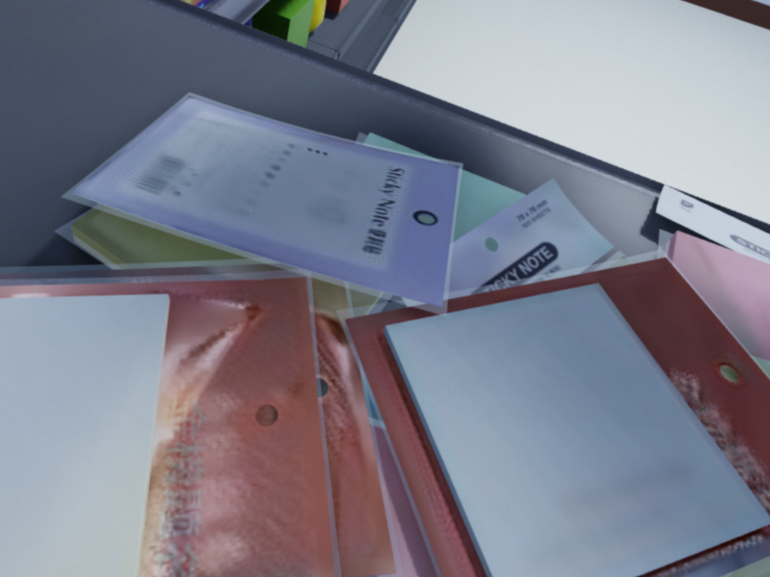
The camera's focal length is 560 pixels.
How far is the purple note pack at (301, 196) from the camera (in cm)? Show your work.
Actual span ≈ 12.7 cm
Edge pixels: (123, 146), (453, 239)
Span in the image = √((453 − 123)² + (239 − 146)²) = 343 px
Distance from the camera = focal length × actual span / span in the image = 560 × 12.7 / 343 = 20.7 cm
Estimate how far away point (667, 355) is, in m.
0.17
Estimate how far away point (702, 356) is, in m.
0.18
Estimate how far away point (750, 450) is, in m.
0.16
